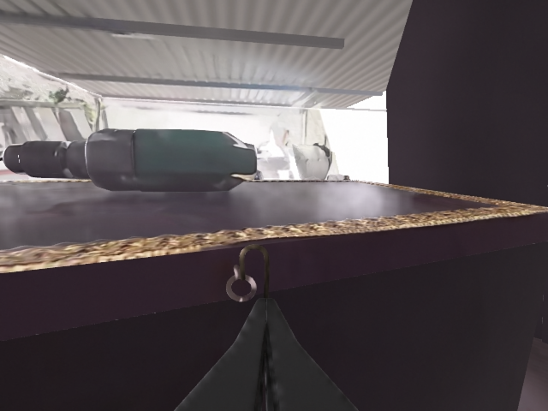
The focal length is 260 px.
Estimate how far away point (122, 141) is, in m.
0.246
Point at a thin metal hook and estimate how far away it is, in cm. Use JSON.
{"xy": [266, 268], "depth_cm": 10.1}
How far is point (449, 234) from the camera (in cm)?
16.1
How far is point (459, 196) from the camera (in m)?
0.274
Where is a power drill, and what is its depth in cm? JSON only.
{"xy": [131, 155], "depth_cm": 24.7}
